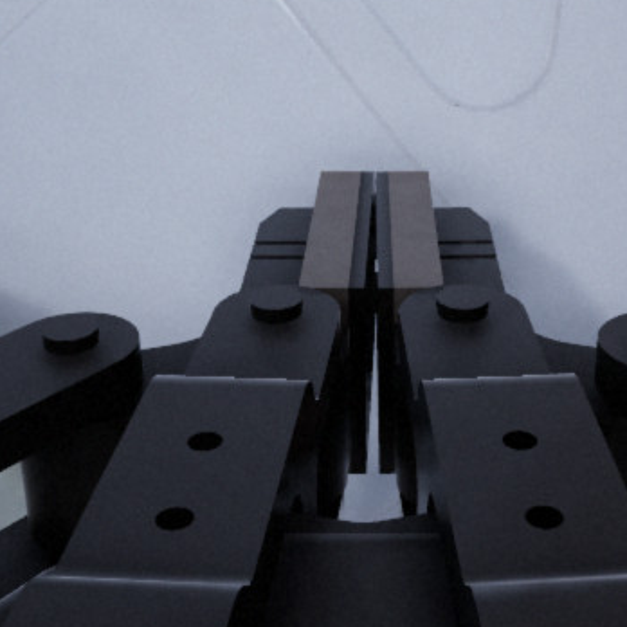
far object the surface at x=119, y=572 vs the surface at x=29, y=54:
the surface at x=29, y=54
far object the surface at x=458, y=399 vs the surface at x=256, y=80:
the surface at x=256, y=80
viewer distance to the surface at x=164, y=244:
19 centimeters
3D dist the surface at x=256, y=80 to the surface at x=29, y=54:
4 centimeters
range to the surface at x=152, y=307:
19 centimeters
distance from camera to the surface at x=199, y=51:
19 centimeters
